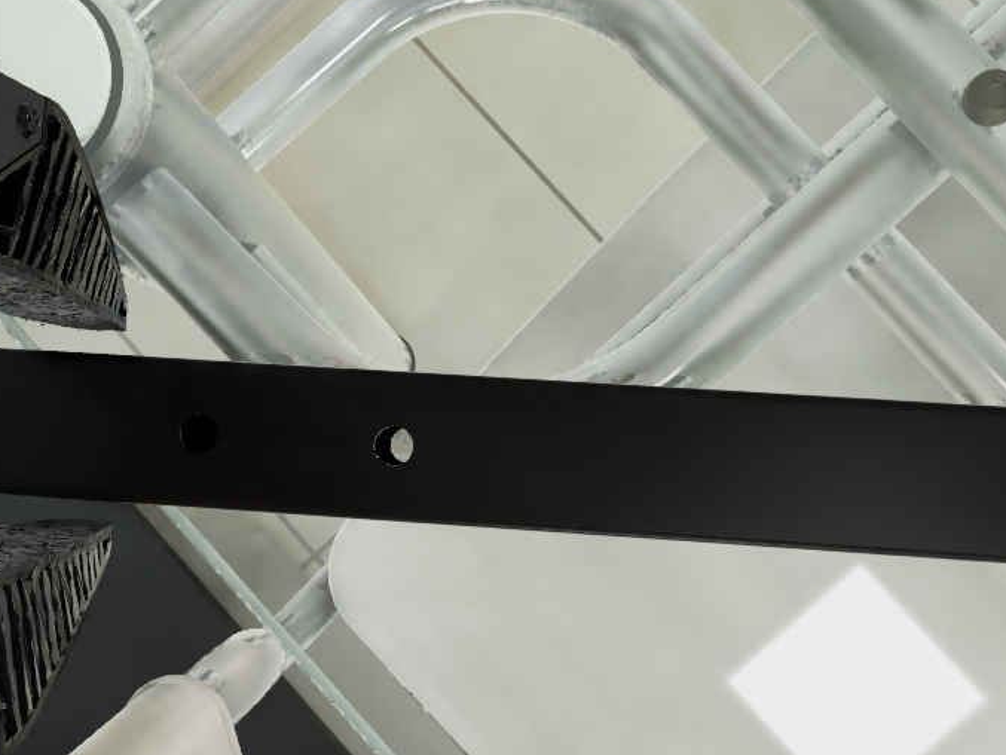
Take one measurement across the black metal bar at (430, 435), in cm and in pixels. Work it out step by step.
Physical size ≈ 2.5 cm
Endpoints: (425, 522), (434, 373)
Size in the image = √((434 - 425)² + (522 - 373)²) = 149 px
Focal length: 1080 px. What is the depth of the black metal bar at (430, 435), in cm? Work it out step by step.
Distance from the camera = focal length × physical size / size in the image = 1080 × 2.5 / 149 = 18.1 cm
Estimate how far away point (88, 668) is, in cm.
68.4
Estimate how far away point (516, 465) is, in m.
0.178
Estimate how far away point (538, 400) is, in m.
0.178
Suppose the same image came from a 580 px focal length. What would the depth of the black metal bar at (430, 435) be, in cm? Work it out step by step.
Distance from the camera = focal length × physical size / size in the image = 580 × 2.5 / 149 = 9.7 cm
